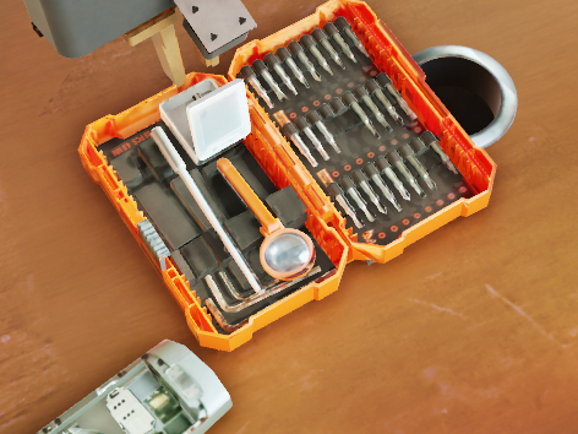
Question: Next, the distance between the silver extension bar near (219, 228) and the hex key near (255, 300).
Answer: 4 cm

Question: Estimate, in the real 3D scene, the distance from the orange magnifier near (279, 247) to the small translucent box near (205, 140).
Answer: 7 cm

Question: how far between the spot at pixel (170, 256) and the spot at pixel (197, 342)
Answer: 5 cm

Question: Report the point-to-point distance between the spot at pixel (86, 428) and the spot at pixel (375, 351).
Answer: 15 cm

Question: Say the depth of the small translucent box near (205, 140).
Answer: 82 cm

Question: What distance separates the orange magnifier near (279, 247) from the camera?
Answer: 80 cm

